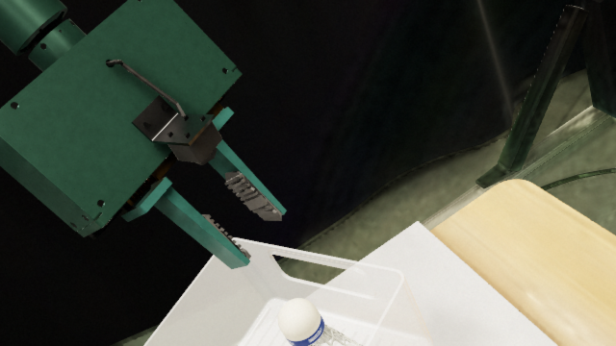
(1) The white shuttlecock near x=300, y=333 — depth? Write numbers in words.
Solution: Thirty-nine centimetres
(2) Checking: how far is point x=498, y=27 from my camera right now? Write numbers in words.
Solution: One hundred fifty-four centimetres
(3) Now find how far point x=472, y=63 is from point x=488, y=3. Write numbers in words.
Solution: Fifteen centimetres
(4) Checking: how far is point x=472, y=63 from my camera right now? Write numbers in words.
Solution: One hundred forty-eight centimetres
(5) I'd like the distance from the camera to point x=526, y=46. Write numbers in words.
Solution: One hundred sixty centimetres
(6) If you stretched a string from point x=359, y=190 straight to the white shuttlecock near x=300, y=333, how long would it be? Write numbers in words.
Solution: One hundred twenty-three centimetres
